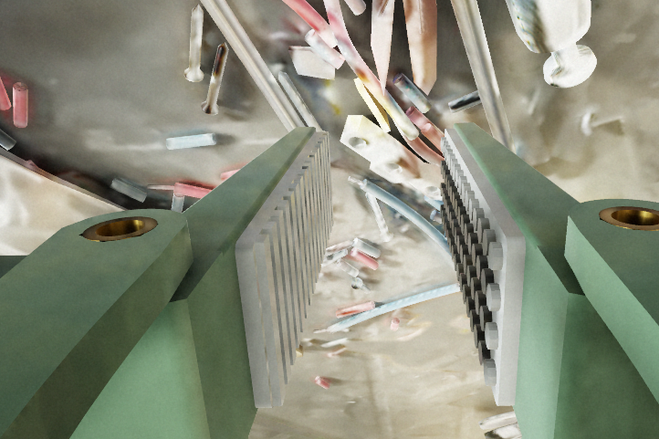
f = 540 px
The arm's lateral step to align the jaws with the pinkish wire offcut at (338,29) is 1.2 centimeters left.
With the gripper as reference, the screwdriver at (470,22) sits to the right.
I need to move sideways to line up with the brown clothespin at (422,52), and the move is 0.9 centimeters right.
Before approaching the light blue wire at (388,306), the arm must first move 0.1 centimeters right and 8.3 centimeters down.
In the gripper's frame, the screwdriver at (470,22) sits relative to its pointing line, up or down, at 3.3 centimeters up.
The lateral shift required before the jaws line up with the white terminal strip at (416,172) is 0.9 centimeters right.
